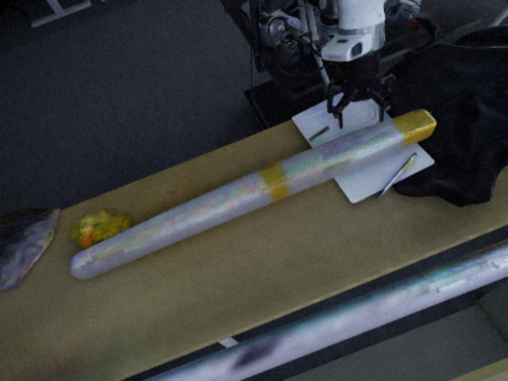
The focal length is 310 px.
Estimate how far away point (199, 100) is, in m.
2.088
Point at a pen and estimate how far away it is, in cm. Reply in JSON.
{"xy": [386, 188], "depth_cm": 65.9}
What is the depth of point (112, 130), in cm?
210.6
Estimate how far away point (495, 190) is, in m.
0.633
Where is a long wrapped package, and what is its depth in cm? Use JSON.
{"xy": [154, 234], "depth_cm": 66.7}
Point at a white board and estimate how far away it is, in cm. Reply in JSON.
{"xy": [369, 184], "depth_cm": 68.2}
